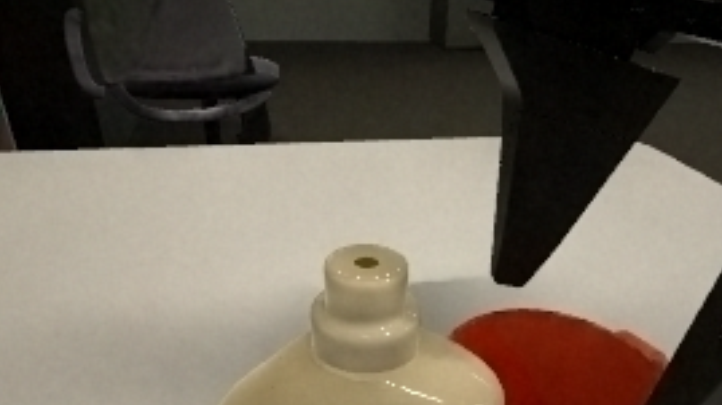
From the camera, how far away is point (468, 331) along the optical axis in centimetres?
16.6

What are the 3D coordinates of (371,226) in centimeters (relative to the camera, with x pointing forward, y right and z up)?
(32.2, 0.7, -1.6)

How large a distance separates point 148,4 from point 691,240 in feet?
4.883

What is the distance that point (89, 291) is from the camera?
25.9cm

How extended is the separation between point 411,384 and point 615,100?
11.5 cm

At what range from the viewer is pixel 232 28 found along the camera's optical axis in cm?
164.0

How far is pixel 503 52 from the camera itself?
0.519 ft

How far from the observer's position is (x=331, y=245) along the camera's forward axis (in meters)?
0.301

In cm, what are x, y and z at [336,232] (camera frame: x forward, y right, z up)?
(31.6, -1.1, -1.8)

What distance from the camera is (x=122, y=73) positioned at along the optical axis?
1586mm

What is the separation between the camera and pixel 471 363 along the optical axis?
3.81 inches

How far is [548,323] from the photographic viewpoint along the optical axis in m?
0.173
